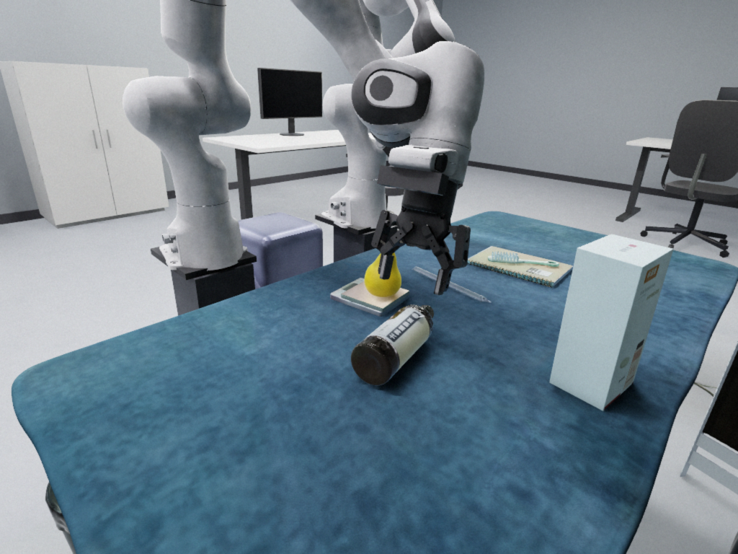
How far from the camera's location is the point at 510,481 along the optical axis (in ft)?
1.560

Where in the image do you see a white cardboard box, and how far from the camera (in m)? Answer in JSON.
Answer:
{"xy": [623, 306], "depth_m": 0.530}

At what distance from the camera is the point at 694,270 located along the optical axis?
1075 millimetres

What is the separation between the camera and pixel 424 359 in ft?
2.244

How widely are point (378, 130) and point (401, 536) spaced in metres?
0.499

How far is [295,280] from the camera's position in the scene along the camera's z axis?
0.940 meters

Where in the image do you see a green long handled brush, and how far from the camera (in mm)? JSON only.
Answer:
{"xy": [515, 259], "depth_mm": 1060}

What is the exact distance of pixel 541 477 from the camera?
0.481 m

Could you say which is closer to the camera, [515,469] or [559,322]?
[515,469]

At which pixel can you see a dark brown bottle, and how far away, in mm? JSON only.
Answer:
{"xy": [380, 348], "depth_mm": 594}

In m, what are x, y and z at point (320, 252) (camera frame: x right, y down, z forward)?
(-0.140, -0.071, 1.252)

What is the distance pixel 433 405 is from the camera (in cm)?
58.6

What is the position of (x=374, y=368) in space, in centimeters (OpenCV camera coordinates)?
(0.8, 12.8, 61.0)

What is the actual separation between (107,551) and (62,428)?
0.202 m

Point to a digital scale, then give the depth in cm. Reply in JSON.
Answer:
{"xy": [352, 291], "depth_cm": 86.4}

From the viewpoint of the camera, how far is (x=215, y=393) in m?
0.595

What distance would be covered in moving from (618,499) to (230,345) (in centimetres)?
55.7

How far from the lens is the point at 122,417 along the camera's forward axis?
0.547 m

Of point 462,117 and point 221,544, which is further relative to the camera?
point 462,117

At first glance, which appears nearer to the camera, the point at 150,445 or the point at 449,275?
the point at 150,445

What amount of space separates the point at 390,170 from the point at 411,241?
0.113 m
